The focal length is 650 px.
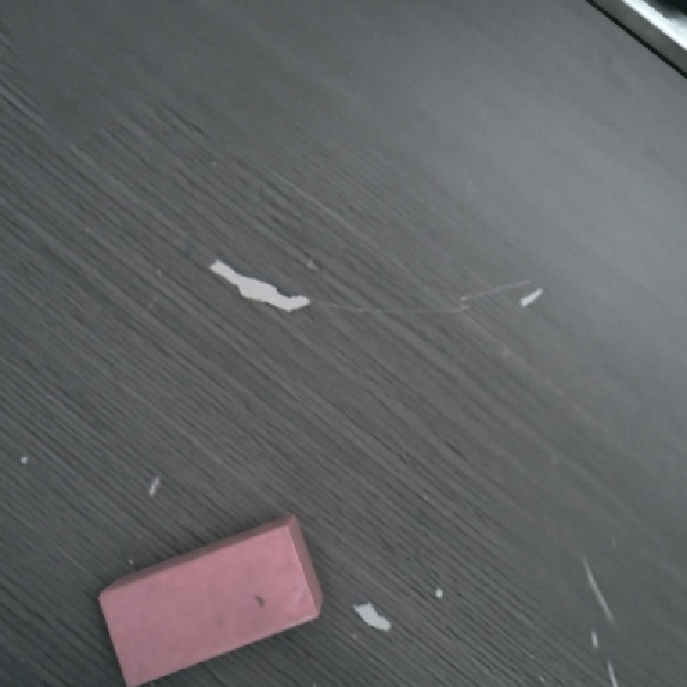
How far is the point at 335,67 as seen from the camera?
8.52 inches

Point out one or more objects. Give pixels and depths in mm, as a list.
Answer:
- pink block (191,617): 203 mm

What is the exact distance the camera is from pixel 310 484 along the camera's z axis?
216 mm

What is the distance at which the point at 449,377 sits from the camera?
0.21 meters

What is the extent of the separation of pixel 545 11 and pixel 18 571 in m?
0.25

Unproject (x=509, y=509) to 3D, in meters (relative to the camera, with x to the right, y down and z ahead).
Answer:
(0.054, 0.053, 0.213)

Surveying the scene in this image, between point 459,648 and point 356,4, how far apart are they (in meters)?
0.22

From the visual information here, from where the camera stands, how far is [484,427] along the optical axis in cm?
21.3

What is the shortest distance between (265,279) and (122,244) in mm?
49

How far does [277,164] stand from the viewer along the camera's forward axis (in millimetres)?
217

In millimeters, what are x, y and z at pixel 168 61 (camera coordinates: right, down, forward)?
(-59, -96, 220)

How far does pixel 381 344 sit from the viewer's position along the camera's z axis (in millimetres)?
215

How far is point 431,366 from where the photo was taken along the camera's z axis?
21.4 cm

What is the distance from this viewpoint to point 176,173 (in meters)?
0.22

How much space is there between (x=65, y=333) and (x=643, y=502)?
7.76 inches
